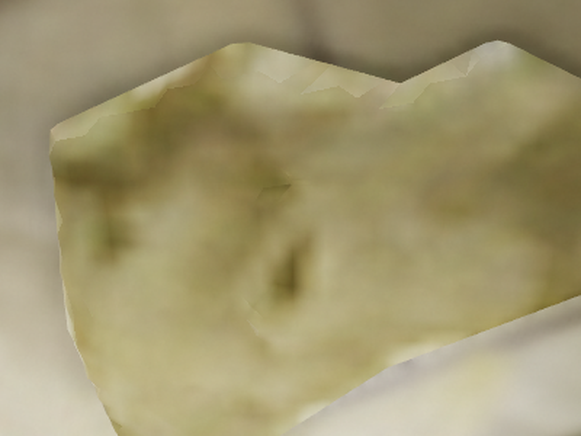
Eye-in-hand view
What's the depth of the spot at pixel <558, 114> in this frame?
A. 192 millimetres
B. 42 millimetres
C. 90 millimetres
Answer: C
Estimate the distance from the camera to the flat olive scrap at <193, 217>.
A. 47 millimetres
B. 189 millimetres
C. 23 millimetres
D. 94 millimetres
Answer: D
How far is the spot at pixel <471, 121> located from the spot at pixel <140, 150>?
A. 23 millimetres
B. 35 millimetres
C. 55 millimetres
D. 85 millimetres
Answer: B
